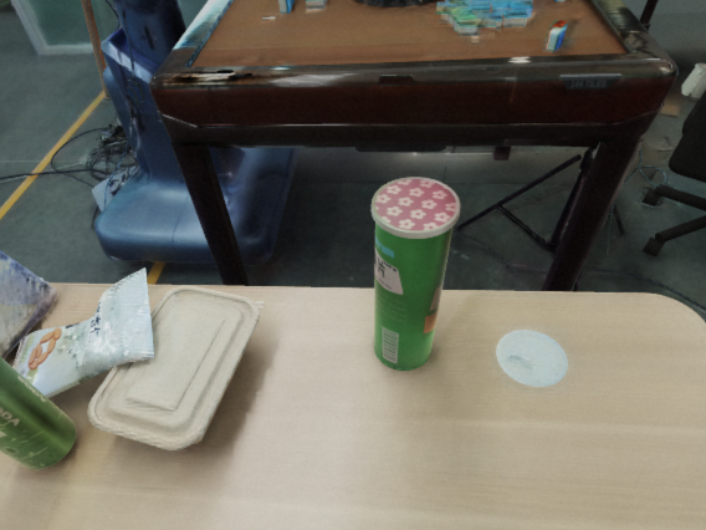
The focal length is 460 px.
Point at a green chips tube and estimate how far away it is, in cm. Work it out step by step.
Pixel: (398, 295)
Edges: (374, 295), (439, 300)
Span in the image = √((439 − 374)² + (300 − 295)²) = 65 px
Actual span ≈ 6.1 cm
Distance from the camera = focal length × actual span ÷ span in the image = 460 × 6.1 ÷ 65 = 43.2 cm
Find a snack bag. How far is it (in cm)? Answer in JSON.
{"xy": [51, 370], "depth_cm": 50.3}
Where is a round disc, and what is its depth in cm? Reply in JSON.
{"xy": [546, 357], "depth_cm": 50.3}
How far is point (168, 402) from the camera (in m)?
0.434
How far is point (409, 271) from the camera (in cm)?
38.9
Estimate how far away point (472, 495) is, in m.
0.420
